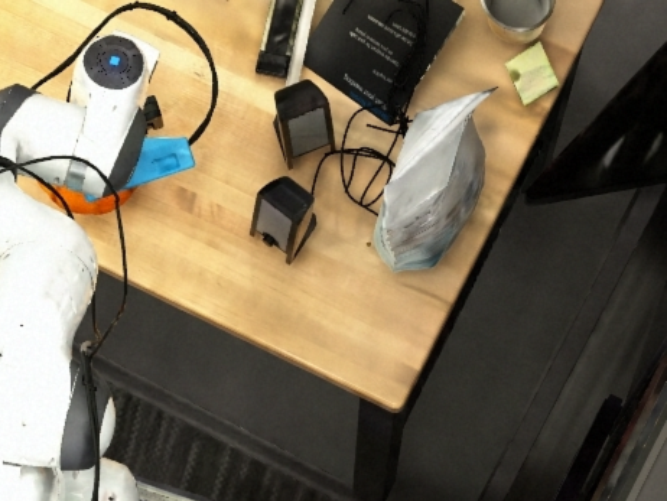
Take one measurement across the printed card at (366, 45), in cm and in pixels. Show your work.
Real size ~ 11.4 cm
Edges: (319, 23), (401, 62)
Size in the image = sqrt((401 - 319)**2 + (62 - 23)**2) = 91 px
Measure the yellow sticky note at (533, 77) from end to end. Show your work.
Real size ~ 6.1 cm
Edges: (521, 52), (542, 95)
Size in the image = sqrt((542 - 521)**2 + (95 - 52)**2) = 48 px
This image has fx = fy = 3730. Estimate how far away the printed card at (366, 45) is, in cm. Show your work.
Depth = focal length * real size / size in the image = 3730 * 11.4 / 91 = 467.3 cm
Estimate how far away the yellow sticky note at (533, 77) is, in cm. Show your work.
Depth = focal length * real size / size in the image = 3730 * 6.1 / 48 = 474.0 cm
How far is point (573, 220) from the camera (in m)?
5.633
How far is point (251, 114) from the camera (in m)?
4.634
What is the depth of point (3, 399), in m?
3.940
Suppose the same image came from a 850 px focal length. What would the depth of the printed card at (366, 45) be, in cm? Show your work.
Depth = focal length * real size / size in the image = 850 * 11.4 / 91 = 106.5 cm
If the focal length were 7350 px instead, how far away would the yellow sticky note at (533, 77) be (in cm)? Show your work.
Depth = focal length * real size / size in the image = 7350 * 6.1 / 48 = 934.1 cm
